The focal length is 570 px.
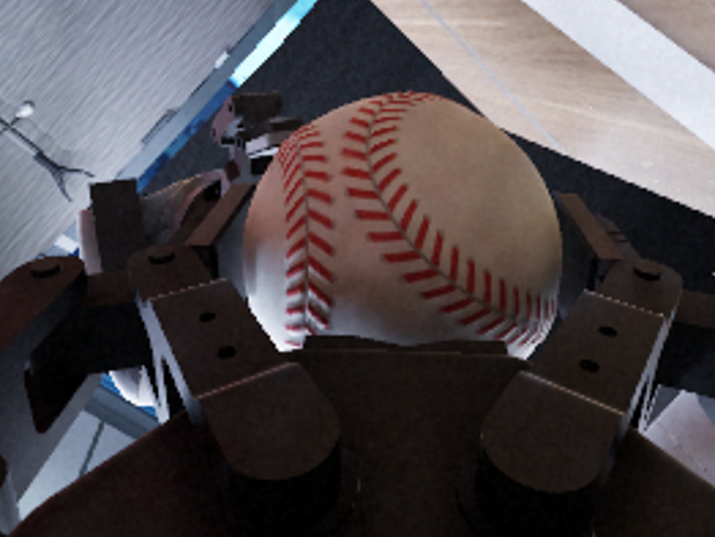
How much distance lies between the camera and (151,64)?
178.1 cm

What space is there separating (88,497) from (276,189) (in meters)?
0.064

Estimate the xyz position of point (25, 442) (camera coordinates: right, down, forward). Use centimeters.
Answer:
(-5.0, 2.5, 9.5)

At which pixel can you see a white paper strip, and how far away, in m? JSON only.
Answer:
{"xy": [631, 36], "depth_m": 0.280}

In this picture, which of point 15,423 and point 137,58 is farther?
point 137,58

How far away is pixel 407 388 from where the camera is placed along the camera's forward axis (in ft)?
0.265

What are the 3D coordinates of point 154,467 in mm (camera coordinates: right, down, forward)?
(-23, 21, 70)

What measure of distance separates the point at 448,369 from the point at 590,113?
0.428m

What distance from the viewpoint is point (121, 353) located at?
0.111 meters

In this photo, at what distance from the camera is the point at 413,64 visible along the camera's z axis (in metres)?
1.850

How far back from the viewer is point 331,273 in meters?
0.105

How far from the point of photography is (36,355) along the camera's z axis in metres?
0.108

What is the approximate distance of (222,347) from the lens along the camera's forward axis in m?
0.079

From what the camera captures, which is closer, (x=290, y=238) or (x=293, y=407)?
(x=293, y=407)

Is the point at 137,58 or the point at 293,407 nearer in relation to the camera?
the point at 293,407

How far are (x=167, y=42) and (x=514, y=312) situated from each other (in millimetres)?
1915

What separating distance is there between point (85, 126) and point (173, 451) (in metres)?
2.009

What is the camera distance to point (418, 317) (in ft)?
0.341
